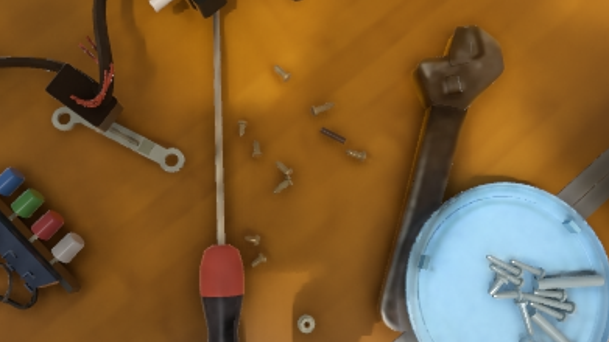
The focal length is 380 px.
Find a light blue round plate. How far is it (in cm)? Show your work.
Location: (506, 212)
Edges: (412, 327), (608, 262)
Size in the image = √((608 − 412)² + (327 − 262)²) = 206 px
Real size ≈ 12.7 cm
Depth = focal length × real size / size in the image = 380 × 12.7 / 206 = 23.4 cm
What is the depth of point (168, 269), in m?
0.238
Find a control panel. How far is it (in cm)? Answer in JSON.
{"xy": [41, 274], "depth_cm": 22.2}
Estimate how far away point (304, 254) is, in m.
0.239
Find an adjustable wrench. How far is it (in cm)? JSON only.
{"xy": [436, 92], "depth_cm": 24.2}
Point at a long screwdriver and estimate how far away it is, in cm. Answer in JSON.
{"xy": [225, 271], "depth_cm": 21.1}
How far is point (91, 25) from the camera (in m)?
0.267
